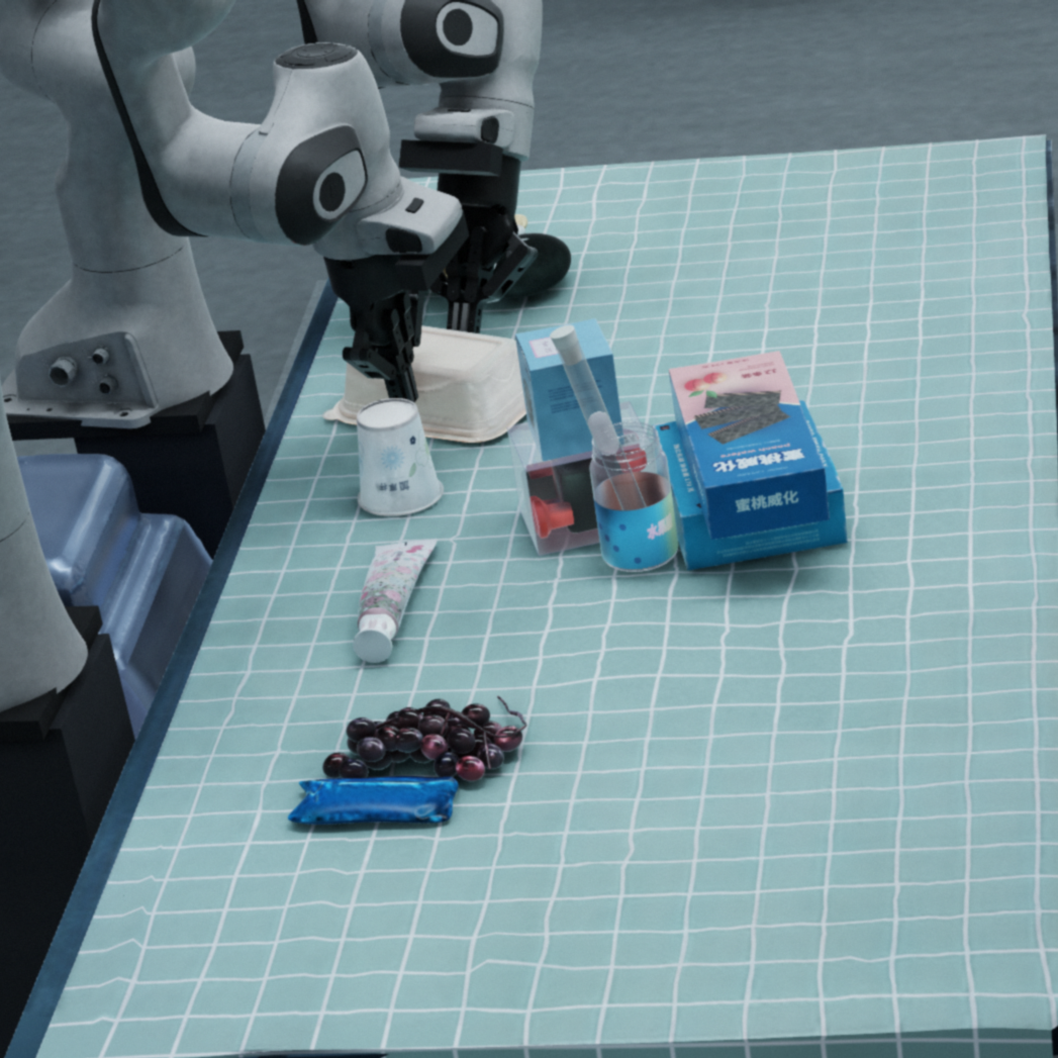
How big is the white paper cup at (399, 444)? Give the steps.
True size ≈ 10.2 cm
Edge pixels: (399, 398), (400, 515)
Size in the image = √((400 − 399)² + (515 − 398)²) = 117 px
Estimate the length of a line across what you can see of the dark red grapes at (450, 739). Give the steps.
True size ≈ 13.5 cm
Edge pixels: (347, 745), (522, 736)
Size in the image = √((522 − 347)² + (745 − 736)²) = 175 px
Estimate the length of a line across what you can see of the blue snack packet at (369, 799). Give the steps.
True size ≈ 11.3 cm
Edge pixels: (302, 800), (453, 799)
Size in the image = √((453 − 302)² + (800 − 799)²) = 151 px
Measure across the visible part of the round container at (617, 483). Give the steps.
True size ≈ 12.2 cm
Edge pixels: (622, 422), (643, 570)
Size in the image = √((643 − 622)² + (570 − 422)²) = 149 px
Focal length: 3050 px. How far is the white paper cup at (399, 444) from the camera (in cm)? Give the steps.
Depth = focal length × true size ÷ size in the image = 3050 × 10.2 ÷ 117 = 265.9 cm
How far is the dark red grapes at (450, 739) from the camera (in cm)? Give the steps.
Depth = focal length × true size ÷ size in the image = 3050 × 13.5 ÷ 175 = 235.3 cm
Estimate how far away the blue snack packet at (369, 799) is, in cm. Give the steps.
Depth = focal length × true size ÷ size in the image = 3050 × 11.3 ÷ 151 = 228.2 cm
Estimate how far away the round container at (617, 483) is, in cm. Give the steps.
Depth = focal length × true size ÷ size in the image = 3050 × 12.2 ÷ 149 = 249.7 cm
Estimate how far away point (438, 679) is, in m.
2.403
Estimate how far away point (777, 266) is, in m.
2.946
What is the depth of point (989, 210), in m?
2.982
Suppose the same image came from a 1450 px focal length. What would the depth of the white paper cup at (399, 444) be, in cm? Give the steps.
Depth = focal length × true size ÷ size in the image = 1450 × 10.2 ÷ 117 = 126.4 cm
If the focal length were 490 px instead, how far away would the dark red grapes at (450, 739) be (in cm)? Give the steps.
Depth = focal length × true size ÷ size in the image = 490 × 13.5 ÷ 175 = 37.8 cm
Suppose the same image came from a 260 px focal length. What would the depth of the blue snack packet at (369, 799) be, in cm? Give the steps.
Depth = focal length × true size ÷ size in the image = 260 × 11.3 ÷ 151 = 19.5 cm
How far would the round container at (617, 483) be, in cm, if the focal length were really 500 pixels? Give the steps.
Depth = focal length × true size ÷ size in the image = 500 × 12.2 ÷ 149 = 40.9 cm
